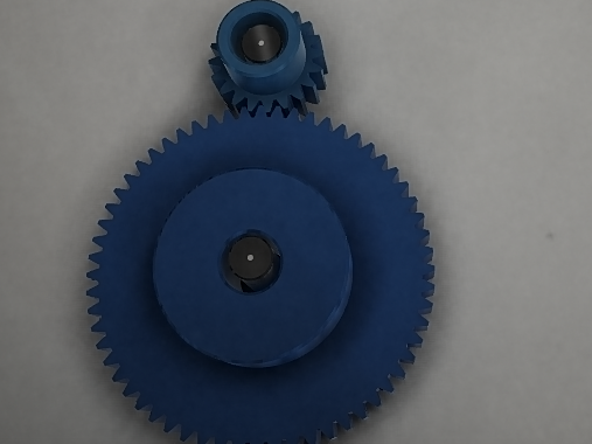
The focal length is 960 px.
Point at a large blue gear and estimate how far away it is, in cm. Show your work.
Location: (159, 268)
Edges: (86, 274), (434, 274)
Apparent span = 434 − 86 = 348 px
True span ≈ 6.3 cm
Depth = focal length × true span / apparent span = 960 × 6.3 / 348 = 17.4 cm
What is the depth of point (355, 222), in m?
0.175
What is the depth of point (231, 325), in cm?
15.9
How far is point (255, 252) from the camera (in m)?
0.164
